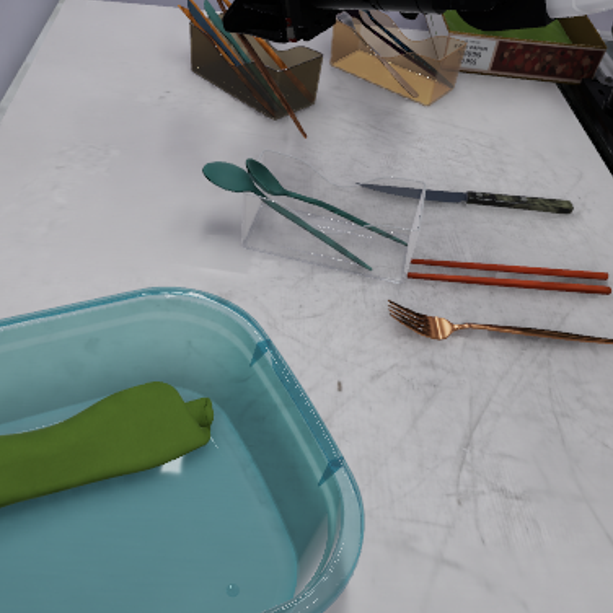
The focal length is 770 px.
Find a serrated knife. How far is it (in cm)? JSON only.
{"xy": [437, 196], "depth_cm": 81.3}
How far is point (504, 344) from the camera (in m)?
0.658
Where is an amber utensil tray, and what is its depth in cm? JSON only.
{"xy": [392, 70], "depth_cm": 97.8}
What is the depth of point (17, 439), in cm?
49.9
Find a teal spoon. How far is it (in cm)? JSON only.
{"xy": [229, 181], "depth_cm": 67.0}
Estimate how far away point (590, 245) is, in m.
0.782
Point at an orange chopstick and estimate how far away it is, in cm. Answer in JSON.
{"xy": [590, 276], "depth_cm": 73.4}
